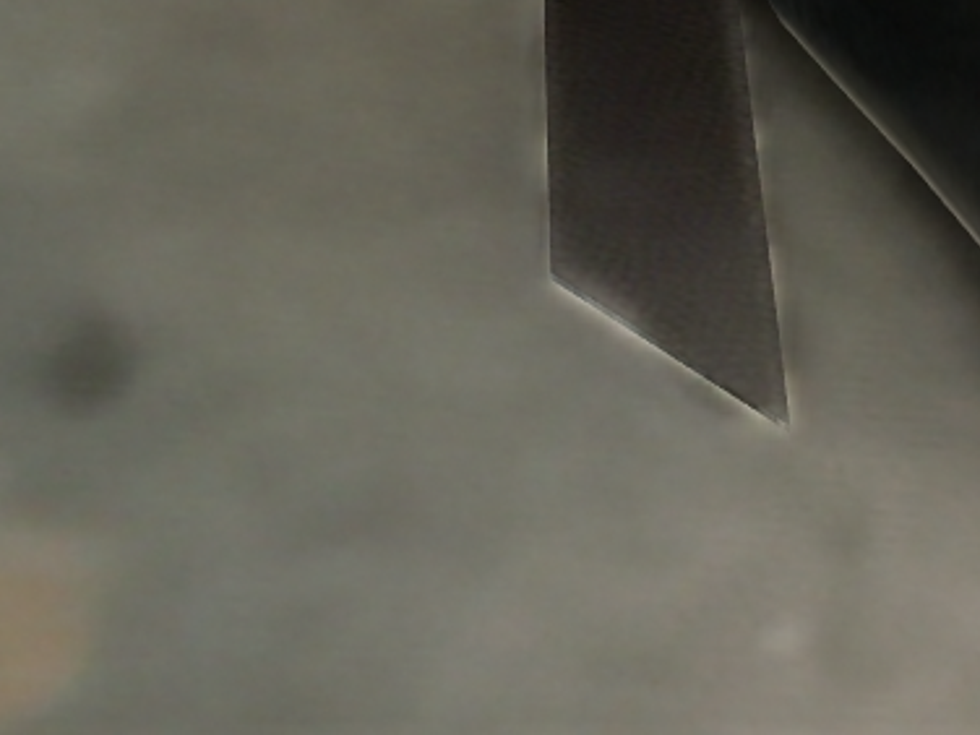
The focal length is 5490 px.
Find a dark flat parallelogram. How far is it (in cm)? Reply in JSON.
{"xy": [632, 191], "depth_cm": 47.8}
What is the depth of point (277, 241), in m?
0.47
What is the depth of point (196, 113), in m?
0.49
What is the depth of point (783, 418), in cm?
45.2
